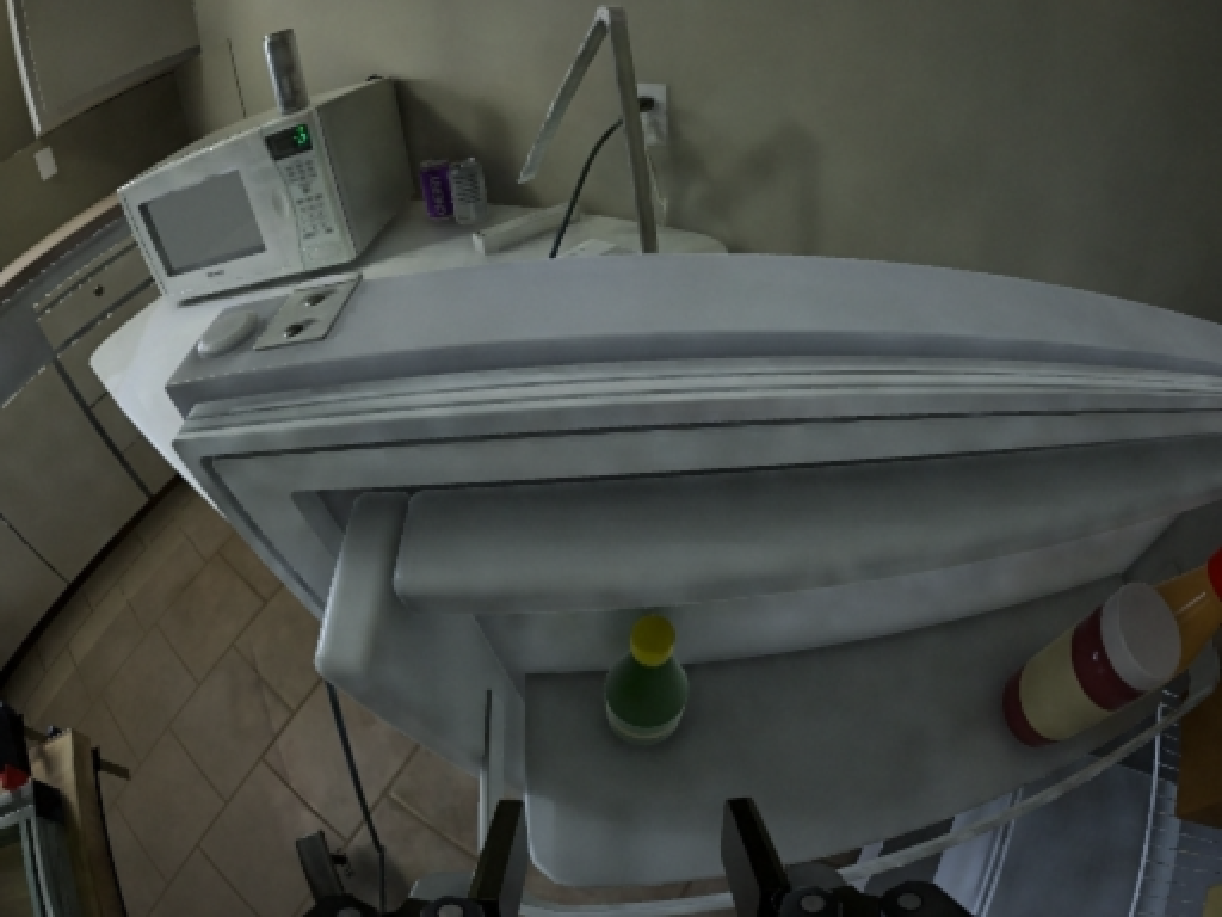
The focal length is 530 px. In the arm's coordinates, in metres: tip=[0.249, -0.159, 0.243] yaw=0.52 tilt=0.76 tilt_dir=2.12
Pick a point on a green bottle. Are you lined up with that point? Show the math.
Green bottle: pixel (657, 677)
Spot straight below the gripper: (624, 837)
Error right in the image ~ 0.015 m
Error up in the image ~ 0.069 m
Image right, in the arm's axes = (cos(yaw), sin(yaw)) = (cos(0.52), sin(0.52)) = (0.868, 0.497)
Image up, in the arm's axes = (-sin(yaw), cos(yaw)) = (-0.497, 0.868)
Move = error right * image right + error up * image up = 0.015 * (0.868, 0.497) + 0.069 * (-0.497, 0.868) = (-0.021, 0.067) m
Target = tip + move = (0.249, -0.159) + (-0.021, 0.067) = (0.228, -0.092) m
Length of the move = sqrt((-0.021)**2 + 0.067**2) = 0.070 m
Lined up (within 0.02 m)? 0.070 >= 0.02, so no
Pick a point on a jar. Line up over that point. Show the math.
Jar: pixel (1079, 688)
Spot straight below the gripper: (624, 837)
Error right in the image ~ 0.265 m
Error up in the image ~ 0.030 m
Image right, in the arm's axes = (cos(yaw), sin(yaw)) = (cos(0.52), sin(0.52)) = (0.868, 0.497)
Image up, in the arm's axes = (-sin(yaw), cos(yaw)) = (-0.497, 0.868)
Move = error right * image right + error up * image up = 0.265 * (0.868, 0.497) + 0.030 * (-0.497, 0.868) = (0.215, 0.158) m
Target = tip + move = (0.249, -0.159) + (0.215, 0.158) = (0.464, -0.001) m
Length of the move = sqrt(0.215**2 + 0.158**2) = 0.267 m
Lined up already (within 0.02 m)? 0.267 >= 0.02, so no
